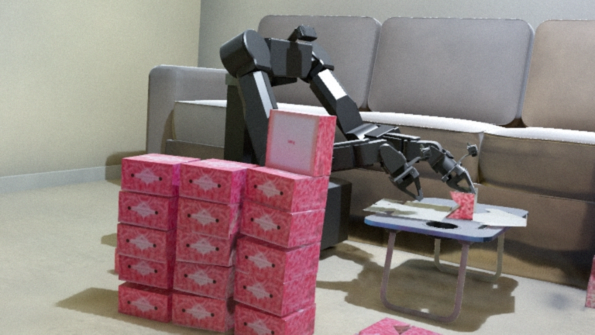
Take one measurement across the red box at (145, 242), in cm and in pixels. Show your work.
Actual span ≈ 8.0 cm
Opposite edges: (144, 258), (147, 227)
Span in the image = √((147 − 144)² + (258 − 227)²) = 31 px
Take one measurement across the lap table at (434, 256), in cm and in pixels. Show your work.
Actual span ≈ 26.6 cm
Opposite edges: (427, 319), (439, 221)
Span in the image = √((439 − 427)² + (319 − 221)²) = 99 px
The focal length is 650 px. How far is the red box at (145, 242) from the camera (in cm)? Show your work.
Distance = focal length × actual span ÷ span in the image = 650 × 8.0 ÷ 31 = 167.7 cm
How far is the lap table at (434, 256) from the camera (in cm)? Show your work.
Distance = focal length × actual span ÷ span in the image = 650 × 26.6 ÷ 99 = 174.6 cm
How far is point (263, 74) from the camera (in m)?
1.935
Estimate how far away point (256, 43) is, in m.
1.952
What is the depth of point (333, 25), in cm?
311.3
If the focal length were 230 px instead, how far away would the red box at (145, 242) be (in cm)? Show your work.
Distance = focal length × actual span ÷ span in the image = 230 × 8.0 ÷ 31 = 59.4 cm
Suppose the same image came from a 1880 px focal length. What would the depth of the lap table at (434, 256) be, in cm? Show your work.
Distance = focal length × actual span ÷ span in the image = 1880 × 26.6 ÷ 99 = 505.1 cm
